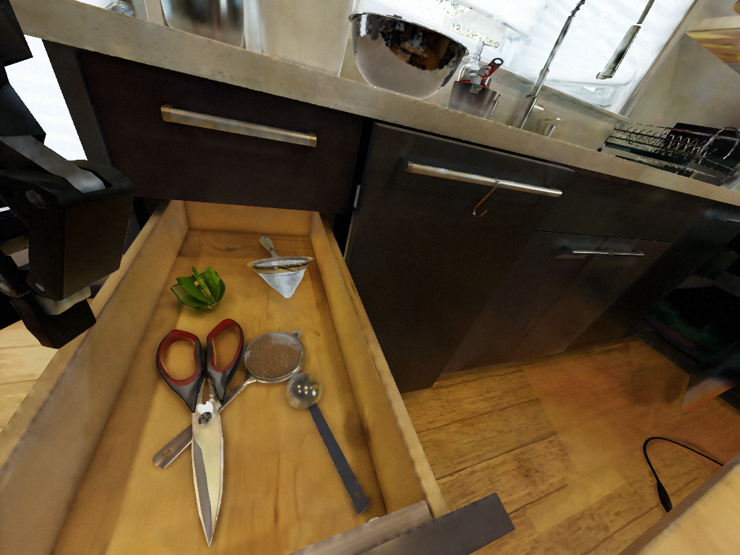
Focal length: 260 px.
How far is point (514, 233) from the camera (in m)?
0.560
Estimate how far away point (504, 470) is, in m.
0.871
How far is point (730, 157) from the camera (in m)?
1.043
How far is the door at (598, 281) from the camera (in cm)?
94.5
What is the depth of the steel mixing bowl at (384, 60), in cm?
40.3
